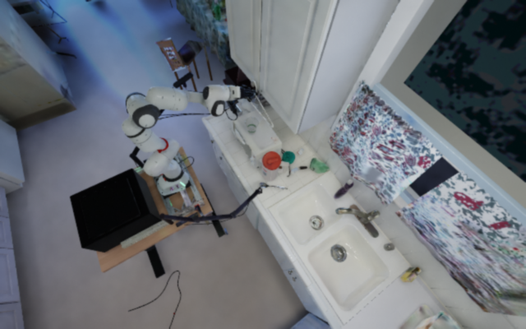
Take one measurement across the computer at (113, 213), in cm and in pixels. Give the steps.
Physical size: about 39.7 cm
Opposite edges: (99, 182), (125, 240)
Size in the image = sqrt((125 - 99)^2 + (240 - 182)^2) = 64 px
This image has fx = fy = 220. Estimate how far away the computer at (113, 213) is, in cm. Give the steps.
Distance from the camera = focal length * physical size / size in the image = 220 * 39.7 / 64 = 136.5 cm
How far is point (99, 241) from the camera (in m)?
1.259
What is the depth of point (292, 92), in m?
1.064
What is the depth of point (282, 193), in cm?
159.7
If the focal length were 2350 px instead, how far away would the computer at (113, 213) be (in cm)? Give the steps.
Distance from the camera = focal length * physical size / size in the image = 2350 * 39.7 / 64 = 1457.7 cm
